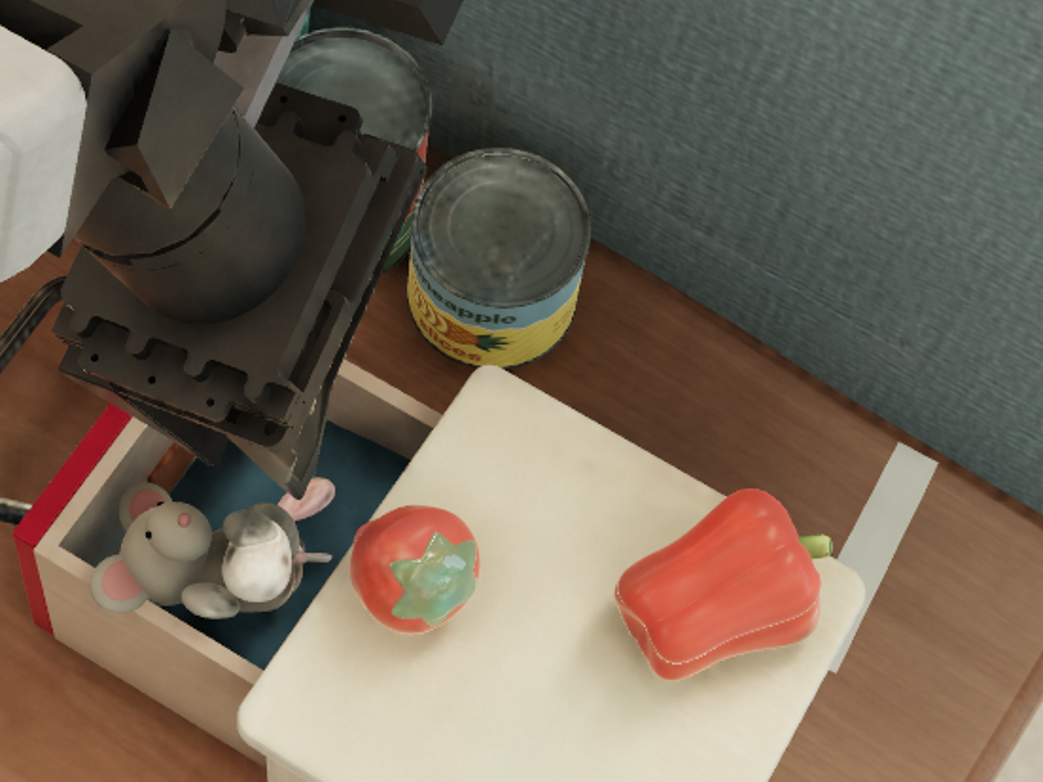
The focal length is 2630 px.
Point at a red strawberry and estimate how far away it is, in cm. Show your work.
Pixel: (434, 557)
Edges: (358, 597), (474, 538)
Apparent size = √((474 − 358)² + (597 − 538)²) = 130 px
Real size ≈ 4.0 cm
Depth = focal length × real size / apparent size = 2630 × 4.0 / 130 = 80.9 cm
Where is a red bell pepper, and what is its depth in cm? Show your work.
Pixel: (731, 550)
Edges: (643, 654), (812, 535)
Apparent size = √((812 − 643)² + (654 − 535)²) = 207 px
Real size ≈ 6.4 cm
Depth = focal length × real size / apparent size = 2630 × 6.4 / 207 = 81.3 cm
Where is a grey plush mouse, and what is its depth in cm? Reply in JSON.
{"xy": [201, 559], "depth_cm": 84.2}
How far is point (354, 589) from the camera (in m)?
0.806
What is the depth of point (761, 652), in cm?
82.5
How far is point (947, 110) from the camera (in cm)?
80.4
